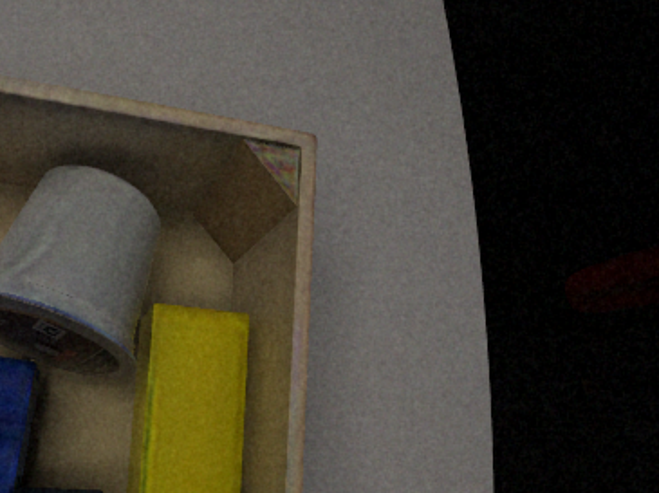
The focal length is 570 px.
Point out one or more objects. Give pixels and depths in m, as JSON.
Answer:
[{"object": "small cup", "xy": [74, 280], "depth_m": 0.128}, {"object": "yellow block", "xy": [204, 363], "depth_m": 0.154}]

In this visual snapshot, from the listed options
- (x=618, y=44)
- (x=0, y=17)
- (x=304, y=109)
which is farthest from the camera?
(x=618, y=44)

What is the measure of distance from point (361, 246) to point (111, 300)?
0.367 ft

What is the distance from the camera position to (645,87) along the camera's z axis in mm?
1546

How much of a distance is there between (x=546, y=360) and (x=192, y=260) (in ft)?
3.77

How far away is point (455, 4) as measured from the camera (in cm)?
136.9

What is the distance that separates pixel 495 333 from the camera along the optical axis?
118.6cm

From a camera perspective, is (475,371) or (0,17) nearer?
(0,17)

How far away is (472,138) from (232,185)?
1.18m

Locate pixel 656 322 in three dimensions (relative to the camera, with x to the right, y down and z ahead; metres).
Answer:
(0.657, 0.174, 1.361)

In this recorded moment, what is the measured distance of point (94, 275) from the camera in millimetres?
132

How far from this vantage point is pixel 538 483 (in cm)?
113.5

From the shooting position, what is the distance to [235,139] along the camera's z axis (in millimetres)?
147

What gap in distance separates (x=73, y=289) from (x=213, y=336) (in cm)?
4.4

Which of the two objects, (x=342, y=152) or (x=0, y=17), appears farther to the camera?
(x=342, y=152)

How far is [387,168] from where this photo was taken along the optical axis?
0.24 meters

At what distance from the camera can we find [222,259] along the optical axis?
19.4 centimetres

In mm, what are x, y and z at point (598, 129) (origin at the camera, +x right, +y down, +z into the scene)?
(552, -235, 1449)
